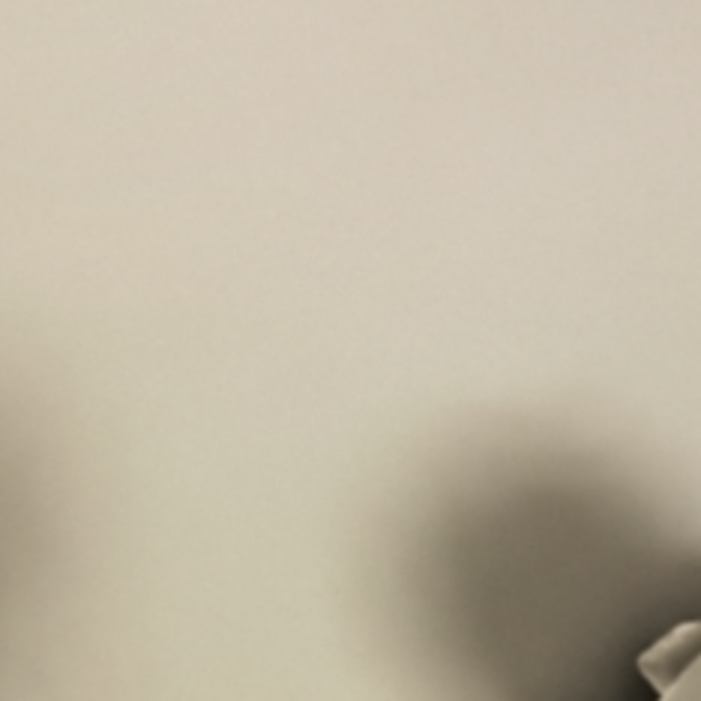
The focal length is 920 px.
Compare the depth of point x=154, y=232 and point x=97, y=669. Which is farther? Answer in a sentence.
Point x=154, y=232 is further away.
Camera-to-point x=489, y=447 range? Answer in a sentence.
It's roughly 15.5 cm from the lens.
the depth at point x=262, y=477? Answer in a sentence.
It's about 14.9 cm away.
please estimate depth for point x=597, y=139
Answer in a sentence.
It's 17.7 cm away.
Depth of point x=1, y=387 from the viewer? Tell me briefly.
15.1 cm or so.
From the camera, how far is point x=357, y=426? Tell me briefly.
15.4 cm from the camera.
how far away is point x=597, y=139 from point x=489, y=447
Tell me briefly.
Around 6.2 cm.
